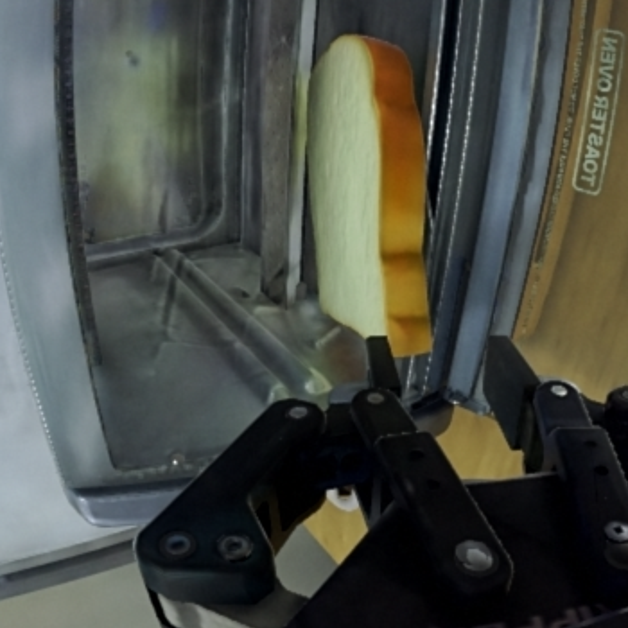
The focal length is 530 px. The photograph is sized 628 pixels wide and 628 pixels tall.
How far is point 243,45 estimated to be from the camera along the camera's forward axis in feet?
1.077

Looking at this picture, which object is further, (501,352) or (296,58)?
(296,58)

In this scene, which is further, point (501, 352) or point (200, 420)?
point (200, 420)

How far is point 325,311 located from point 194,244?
0.141 m

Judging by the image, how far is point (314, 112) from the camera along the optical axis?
25.2 cm

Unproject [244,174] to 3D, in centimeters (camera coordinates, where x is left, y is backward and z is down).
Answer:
(5.0, -36.6, -9.9)

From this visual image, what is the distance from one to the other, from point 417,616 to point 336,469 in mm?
56

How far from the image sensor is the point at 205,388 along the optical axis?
0.237 meters

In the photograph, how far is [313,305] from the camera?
311 mm

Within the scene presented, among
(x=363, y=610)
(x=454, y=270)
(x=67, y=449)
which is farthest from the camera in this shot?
(x=454, y=270)

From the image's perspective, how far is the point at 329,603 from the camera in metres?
0.072

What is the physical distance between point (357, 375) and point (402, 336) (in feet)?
0.203

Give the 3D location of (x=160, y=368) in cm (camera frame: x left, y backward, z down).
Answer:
(7.4, -24.8, 2.7)

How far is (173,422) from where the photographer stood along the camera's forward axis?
21.5 cm

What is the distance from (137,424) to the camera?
0.695 ft

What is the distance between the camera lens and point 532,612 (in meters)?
0.066

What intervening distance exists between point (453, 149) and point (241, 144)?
0.212 metres
